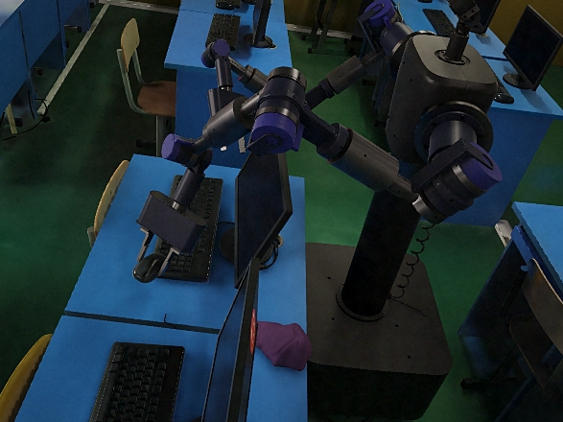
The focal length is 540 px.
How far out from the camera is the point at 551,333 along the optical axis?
5.512ft

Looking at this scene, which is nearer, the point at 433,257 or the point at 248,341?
the point at 248,341

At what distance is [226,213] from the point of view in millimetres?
1682

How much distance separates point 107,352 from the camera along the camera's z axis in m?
1.233

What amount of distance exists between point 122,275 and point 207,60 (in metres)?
0.721

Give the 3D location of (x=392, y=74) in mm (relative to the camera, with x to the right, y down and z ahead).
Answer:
(333, -409, 1605)

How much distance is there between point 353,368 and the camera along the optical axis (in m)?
1.729

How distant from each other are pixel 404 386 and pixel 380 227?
0.564 m

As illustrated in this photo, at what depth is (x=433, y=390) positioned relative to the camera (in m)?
1.823

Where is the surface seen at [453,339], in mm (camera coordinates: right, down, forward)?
(773, 576, 2428)

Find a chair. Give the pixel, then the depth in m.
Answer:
(550, 308), 1.674 m

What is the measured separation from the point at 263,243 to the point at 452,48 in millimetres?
673

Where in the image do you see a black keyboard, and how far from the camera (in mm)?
[143, 372], 1184 mm

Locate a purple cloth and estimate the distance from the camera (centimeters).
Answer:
(279, 340), 127.7 centimeters

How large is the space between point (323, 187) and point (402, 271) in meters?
1.155

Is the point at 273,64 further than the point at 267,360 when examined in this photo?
Yes

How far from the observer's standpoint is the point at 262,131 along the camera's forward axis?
2.981 feet

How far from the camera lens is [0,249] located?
2.419 m

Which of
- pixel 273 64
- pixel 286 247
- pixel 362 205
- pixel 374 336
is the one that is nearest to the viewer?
pixel 286 247

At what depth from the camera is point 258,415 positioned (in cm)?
117.1

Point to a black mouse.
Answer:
(151, 265)
